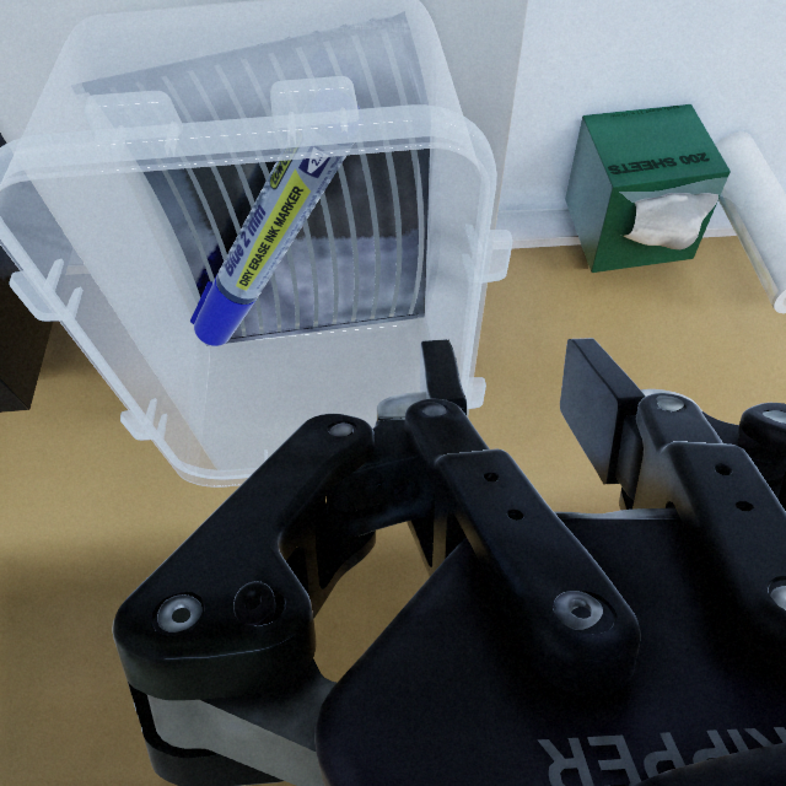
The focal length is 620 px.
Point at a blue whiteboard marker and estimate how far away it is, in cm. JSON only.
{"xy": [280, 203], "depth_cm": 21.4}
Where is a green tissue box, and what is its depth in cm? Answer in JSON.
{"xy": [628, 159], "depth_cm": 62.1}
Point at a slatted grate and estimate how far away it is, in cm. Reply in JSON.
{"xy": [386, 249], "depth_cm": 26.2}
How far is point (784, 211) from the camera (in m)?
0.630
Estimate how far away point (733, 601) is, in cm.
7.4
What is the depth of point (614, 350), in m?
0.675
